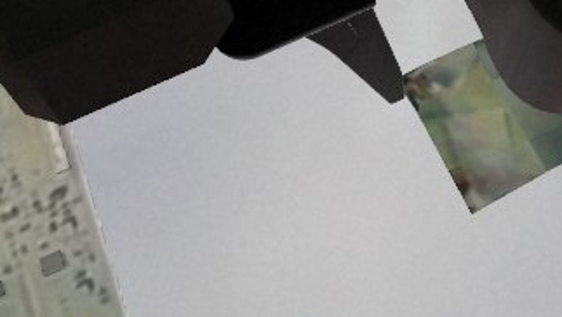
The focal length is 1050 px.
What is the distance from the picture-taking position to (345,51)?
0.718 ft

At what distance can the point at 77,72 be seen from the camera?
16.9cm

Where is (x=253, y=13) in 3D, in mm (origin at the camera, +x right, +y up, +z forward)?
(-5, 26, 186)

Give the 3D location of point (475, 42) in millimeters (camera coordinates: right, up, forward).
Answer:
(55, 33, 294)

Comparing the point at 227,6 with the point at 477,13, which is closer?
the point at 477,13

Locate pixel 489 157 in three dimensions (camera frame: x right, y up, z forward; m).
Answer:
(0.056, 0.000, 0.278)

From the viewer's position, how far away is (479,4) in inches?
5.56

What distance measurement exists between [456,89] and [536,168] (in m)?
0.03

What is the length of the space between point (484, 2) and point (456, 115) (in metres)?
0.15

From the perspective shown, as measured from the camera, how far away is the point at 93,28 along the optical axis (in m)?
0.16

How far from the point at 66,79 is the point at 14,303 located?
0.438ft

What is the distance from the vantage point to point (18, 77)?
167 mm

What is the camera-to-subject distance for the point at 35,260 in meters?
0.29

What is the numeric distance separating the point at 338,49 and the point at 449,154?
7.5cm

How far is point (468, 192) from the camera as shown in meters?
0.28

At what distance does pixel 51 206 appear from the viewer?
0.976ft

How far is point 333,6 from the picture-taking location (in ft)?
0.60

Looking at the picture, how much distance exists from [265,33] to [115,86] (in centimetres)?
2.8
